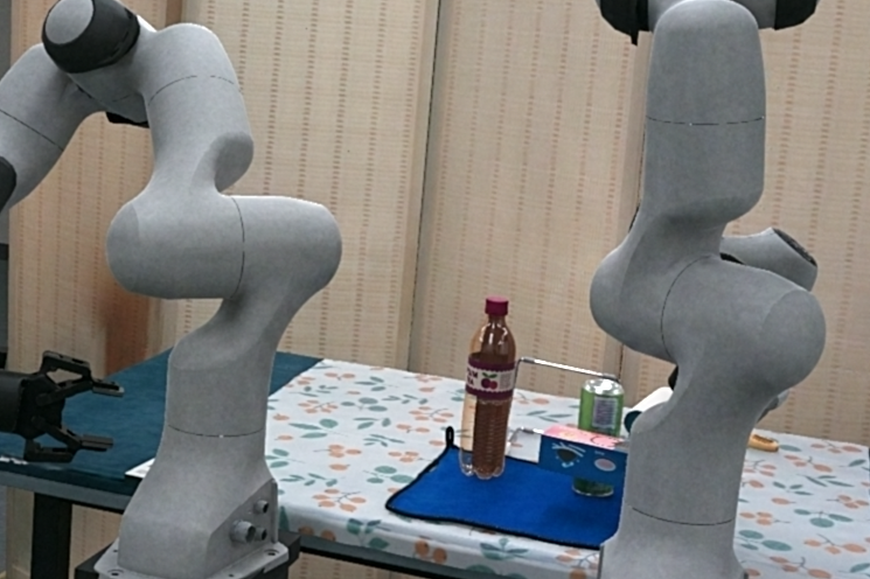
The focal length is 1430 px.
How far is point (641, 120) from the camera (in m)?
2.432
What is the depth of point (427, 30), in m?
2.749
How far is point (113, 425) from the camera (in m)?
2.037
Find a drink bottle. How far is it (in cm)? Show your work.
Location: (496, 362)
Endpoints: (479, 477), (496, 316)
Apparent size = sqrt((496 - 479)^2 + (477 - 316)^2) = 162 px
Physical size: about 21.7 cm
Distance from the camera = focal length * physical size / apparent size = 1430 * 21.7 / 162 = 191.5 cm
